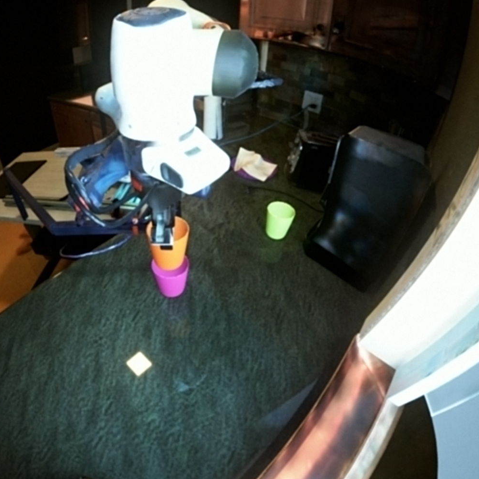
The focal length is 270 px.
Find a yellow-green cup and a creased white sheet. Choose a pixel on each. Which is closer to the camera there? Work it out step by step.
Yellow-green cup: pixel (275, 218), depth ~ 67.1 cm
Creased white sheet: pixel (252, 165), depth ~ 97.0 cm
Comparison: 67.1 < 97.0
Answer: yellow-green cup
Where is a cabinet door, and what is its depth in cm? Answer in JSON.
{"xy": [410, 33], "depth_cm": 48.7}
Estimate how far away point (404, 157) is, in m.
0.378
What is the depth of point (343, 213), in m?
0.548
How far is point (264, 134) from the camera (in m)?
1.303
